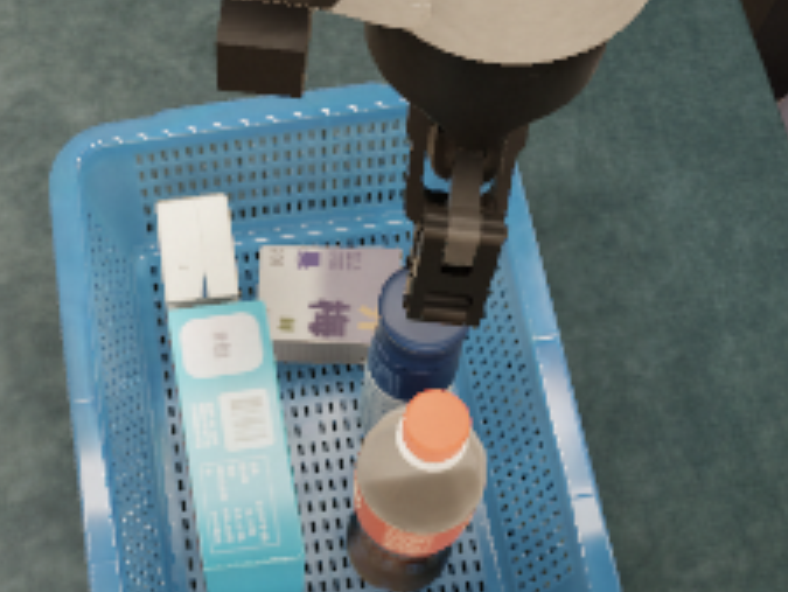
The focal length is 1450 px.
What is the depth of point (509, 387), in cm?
82.9
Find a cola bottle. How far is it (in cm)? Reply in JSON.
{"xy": [429, 509], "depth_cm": 67.8}
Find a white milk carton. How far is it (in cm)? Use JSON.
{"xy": [183, 267], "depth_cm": 81.8}
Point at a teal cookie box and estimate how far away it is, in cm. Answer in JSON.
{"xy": [246, 541], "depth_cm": 69.6}
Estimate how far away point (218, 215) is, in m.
0.831
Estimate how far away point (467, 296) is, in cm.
48.6
